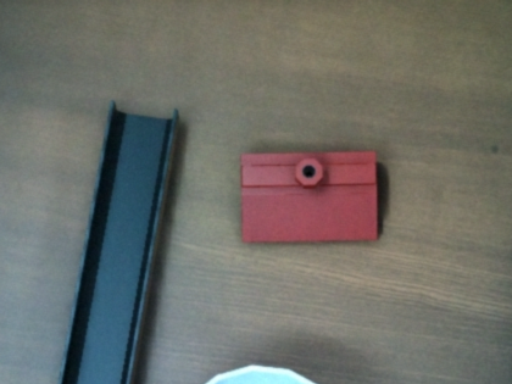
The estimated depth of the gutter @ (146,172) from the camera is 1.46 meters.
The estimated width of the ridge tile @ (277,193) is 0.07 meters.
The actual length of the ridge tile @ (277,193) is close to 0.11 meters.
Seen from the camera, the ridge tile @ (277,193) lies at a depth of 1.43 meters.
